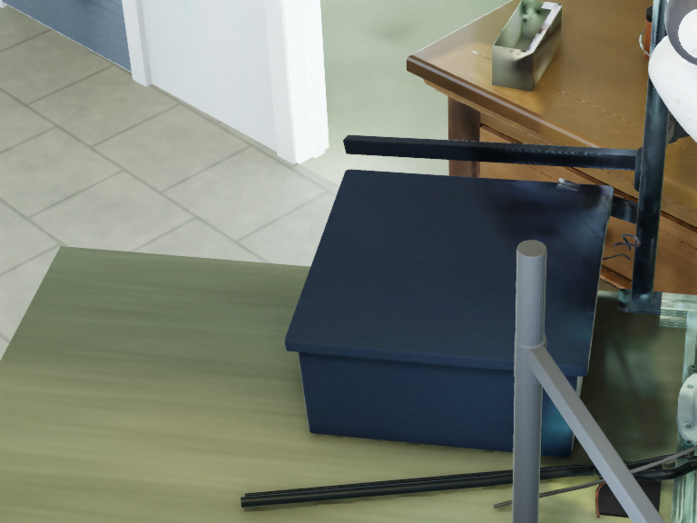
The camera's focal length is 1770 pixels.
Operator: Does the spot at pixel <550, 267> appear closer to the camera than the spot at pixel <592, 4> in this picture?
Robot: yes
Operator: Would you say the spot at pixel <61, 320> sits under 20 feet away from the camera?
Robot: yes
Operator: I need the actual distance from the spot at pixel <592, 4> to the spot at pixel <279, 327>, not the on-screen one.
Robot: roughly 3.1 feet
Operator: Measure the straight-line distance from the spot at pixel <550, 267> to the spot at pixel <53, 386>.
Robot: roughly 2.4 feet
